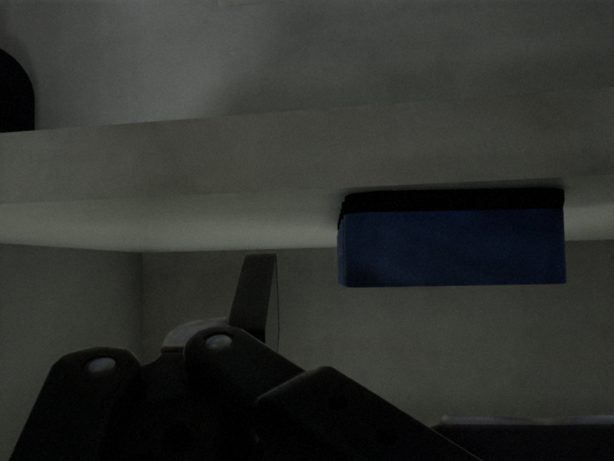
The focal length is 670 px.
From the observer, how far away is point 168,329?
0.473 meters

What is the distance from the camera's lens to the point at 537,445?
3.58 inches

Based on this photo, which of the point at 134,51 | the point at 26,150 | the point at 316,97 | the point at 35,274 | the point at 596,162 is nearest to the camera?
the point at 596,162

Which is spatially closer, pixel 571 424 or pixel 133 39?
pixel 571 424

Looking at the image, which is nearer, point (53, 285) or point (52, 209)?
point (52, 209)

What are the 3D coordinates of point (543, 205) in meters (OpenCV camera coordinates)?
(0.054, -0.006, 0.152)

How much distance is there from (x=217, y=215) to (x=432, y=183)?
0.083m

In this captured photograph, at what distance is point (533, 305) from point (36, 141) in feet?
1.106

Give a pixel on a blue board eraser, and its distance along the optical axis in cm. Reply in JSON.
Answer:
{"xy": [392, 232], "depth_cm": 15.3}

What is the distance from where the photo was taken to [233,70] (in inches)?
18.94

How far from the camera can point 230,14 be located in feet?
1.589

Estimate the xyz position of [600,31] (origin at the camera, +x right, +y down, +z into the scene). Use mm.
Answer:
(188, -127, 427)

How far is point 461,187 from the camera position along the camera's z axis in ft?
0.493

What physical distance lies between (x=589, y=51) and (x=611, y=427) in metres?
0.388

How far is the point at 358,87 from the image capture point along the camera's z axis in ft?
1.509

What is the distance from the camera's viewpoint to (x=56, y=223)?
22.5 centimetres

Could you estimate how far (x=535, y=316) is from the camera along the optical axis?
419 mm

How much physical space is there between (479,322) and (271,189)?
12.11 inches
